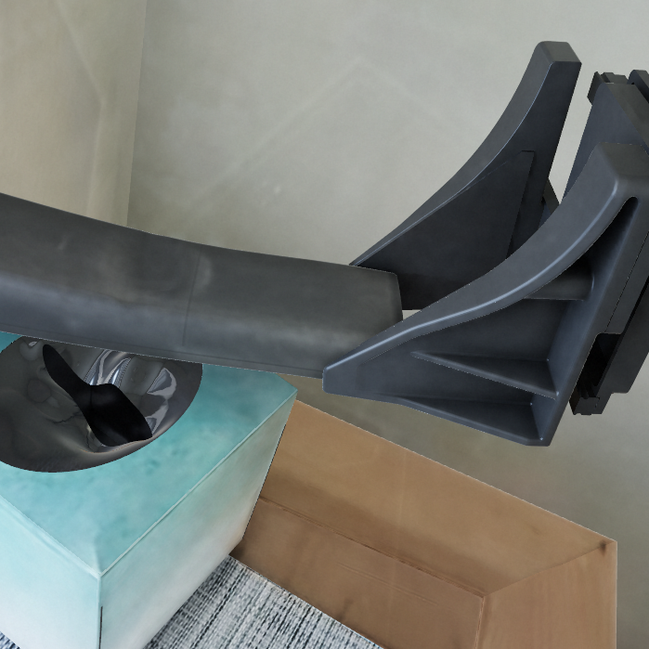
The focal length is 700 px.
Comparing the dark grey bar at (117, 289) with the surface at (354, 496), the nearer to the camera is the dark grey bar at (117, 289).
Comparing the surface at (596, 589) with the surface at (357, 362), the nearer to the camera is the surface at (357, 362).
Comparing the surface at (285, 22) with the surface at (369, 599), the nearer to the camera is the surface at (369, 599).
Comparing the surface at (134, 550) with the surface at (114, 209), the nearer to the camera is the surface at (134, 550).
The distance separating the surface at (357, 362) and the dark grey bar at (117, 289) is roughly 83 mm.
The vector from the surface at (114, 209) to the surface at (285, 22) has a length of 263 mm.
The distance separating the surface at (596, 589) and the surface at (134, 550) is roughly 309 mm.
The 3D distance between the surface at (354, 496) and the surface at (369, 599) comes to 64 mm.
